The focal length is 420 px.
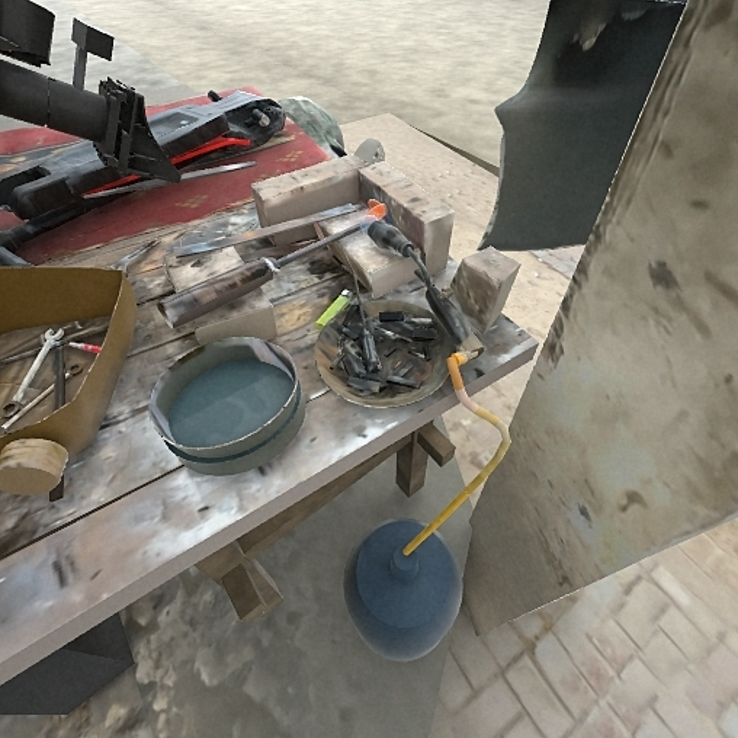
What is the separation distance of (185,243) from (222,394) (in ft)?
1.281

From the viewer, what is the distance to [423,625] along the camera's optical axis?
767 millimetres

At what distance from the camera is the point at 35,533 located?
44.7 cm

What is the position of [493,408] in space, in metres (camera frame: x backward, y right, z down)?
(-1.958, 0.597, 0.164)

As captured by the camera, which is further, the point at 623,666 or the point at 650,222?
the point at 623,666

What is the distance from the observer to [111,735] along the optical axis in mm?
970

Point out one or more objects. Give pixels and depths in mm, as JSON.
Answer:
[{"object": "metal bowl", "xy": [439, 369], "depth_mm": 517}, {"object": "gas cylinder", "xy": [408, 599], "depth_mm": 771}]

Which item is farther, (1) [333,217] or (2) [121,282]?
(1) [333,217]

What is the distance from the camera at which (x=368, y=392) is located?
1.648 feet

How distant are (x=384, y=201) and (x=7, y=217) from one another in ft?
2.406

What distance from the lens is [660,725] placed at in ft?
4.089

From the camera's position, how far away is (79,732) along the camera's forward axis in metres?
0.977

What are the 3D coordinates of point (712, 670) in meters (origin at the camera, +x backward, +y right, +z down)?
(-1.316, 1.075, 0.920)

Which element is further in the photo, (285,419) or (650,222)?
(285,419)

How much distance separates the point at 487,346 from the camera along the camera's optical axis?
561mm

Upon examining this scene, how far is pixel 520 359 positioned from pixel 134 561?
49.5cm

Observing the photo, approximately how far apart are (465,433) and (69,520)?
1615 mm

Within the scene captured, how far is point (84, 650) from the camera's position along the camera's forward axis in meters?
0.879
